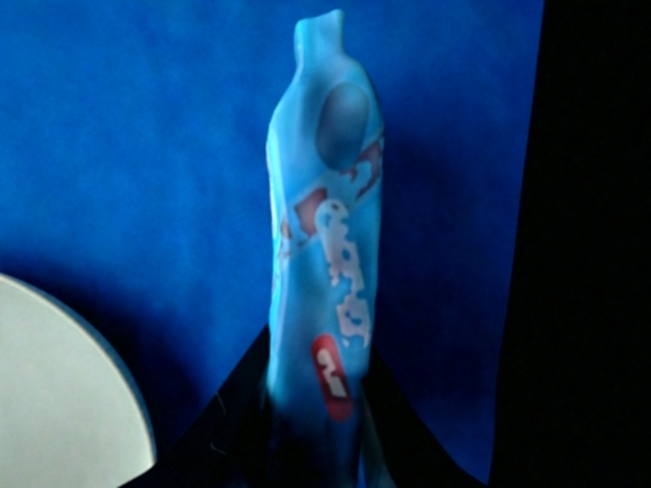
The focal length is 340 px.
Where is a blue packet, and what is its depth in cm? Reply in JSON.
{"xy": [316, 402], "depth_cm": 9.9}
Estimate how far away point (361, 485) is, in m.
0.19
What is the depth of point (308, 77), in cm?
8.6
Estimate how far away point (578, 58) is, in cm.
16.4
